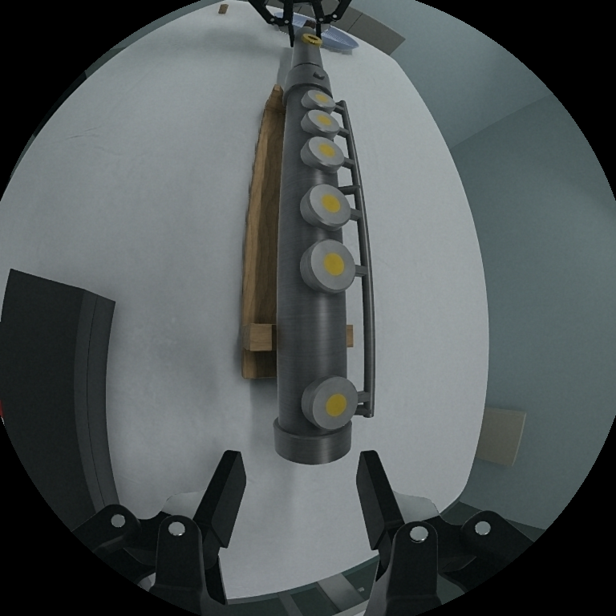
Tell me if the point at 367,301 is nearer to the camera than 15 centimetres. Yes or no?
yes
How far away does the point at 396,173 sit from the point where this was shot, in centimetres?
Its depth is about 20.6 centimetres.
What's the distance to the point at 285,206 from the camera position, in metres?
Maybe 0.097 metres.
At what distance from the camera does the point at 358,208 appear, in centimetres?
Looks like 9.8 centimetres.
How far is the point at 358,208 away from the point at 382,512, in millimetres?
approx 120 millimetres
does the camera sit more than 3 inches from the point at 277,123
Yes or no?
yes
